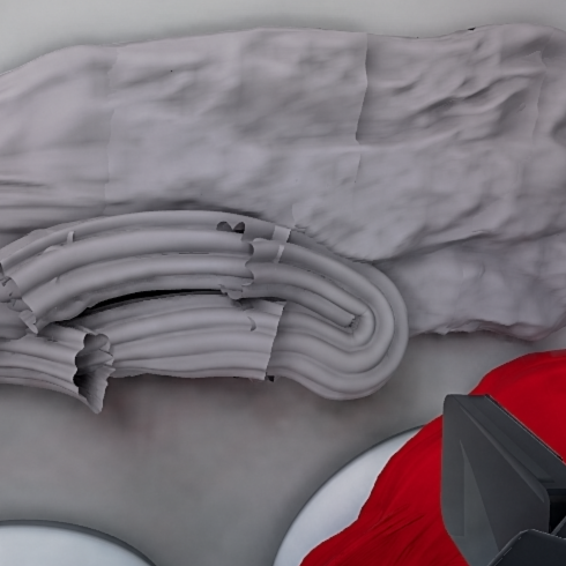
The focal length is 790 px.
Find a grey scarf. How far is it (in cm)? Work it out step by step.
Pixel: (188, 200)
Edges: (173, 35), (193, 377)
Span in the image = sqrt((193 - 173)**2 + (377 - 35)**2) = 343 px
True span ~ 11.9 cm
Depth = focal length * true span / span in the image = 790 * 11.9 / 343 = 27.4 cm
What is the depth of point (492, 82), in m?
0.29
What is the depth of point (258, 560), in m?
0.35
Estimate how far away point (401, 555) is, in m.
0.29
